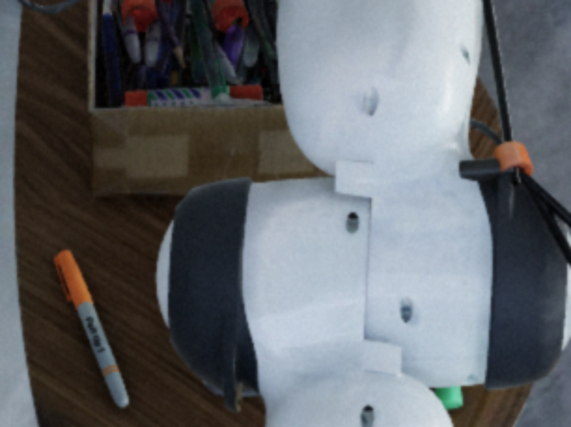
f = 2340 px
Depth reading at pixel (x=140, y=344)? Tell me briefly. Around 1.68 m.
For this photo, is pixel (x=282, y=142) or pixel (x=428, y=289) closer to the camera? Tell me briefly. Pixel (x=428, y=289).
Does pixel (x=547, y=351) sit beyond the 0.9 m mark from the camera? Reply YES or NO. YES.
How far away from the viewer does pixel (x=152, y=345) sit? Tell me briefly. Somewhere near 1.68 m.
